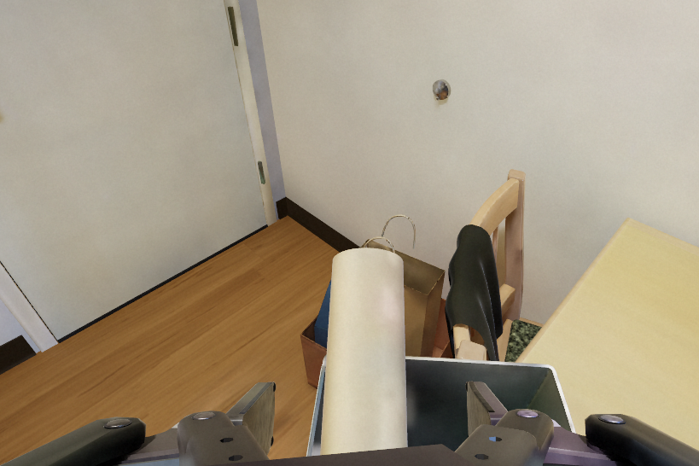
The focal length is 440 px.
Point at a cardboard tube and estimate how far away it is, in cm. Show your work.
Position in the image: (371, 295)
Endpoints: (327, 351), (405, 349)
Size in the image = sqrt((405 - 327)**2 + (351 - 349)**2) = 78 px
Physical size ~ 4.4 cm
Depth = focal length * physical size / size in the image = 440 * 4.4 / 78 = 24.8 cm
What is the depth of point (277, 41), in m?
1.580
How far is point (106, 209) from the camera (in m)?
1.475
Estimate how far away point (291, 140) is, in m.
1.818
